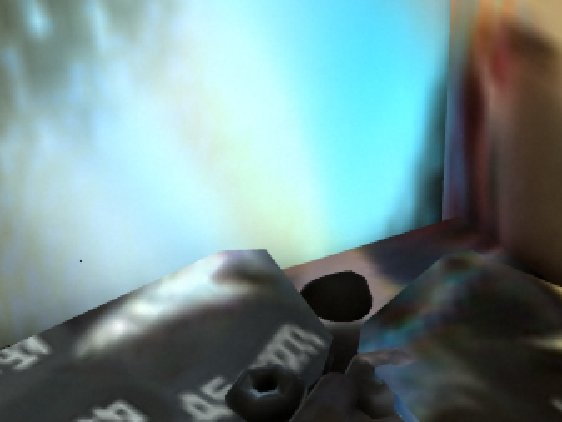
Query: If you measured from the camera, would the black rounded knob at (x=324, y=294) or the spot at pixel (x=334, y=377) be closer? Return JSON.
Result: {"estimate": "spot at pixel (x=334, y=377)"}
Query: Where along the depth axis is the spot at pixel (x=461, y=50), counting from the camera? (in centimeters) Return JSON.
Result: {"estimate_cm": 16.6}
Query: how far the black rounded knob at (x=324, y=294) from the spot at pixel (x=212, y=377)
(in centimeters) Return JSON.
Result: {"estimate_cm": 2.5}
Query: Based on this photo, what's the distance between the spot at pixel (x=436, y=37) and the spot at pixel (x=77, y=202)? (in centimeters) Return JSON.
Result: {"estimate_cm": 6.8}
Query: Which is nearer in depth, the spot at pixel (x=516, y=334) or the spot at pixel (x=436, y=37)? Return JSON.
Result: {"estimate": "spot at pixel (x=516, y=334)"}
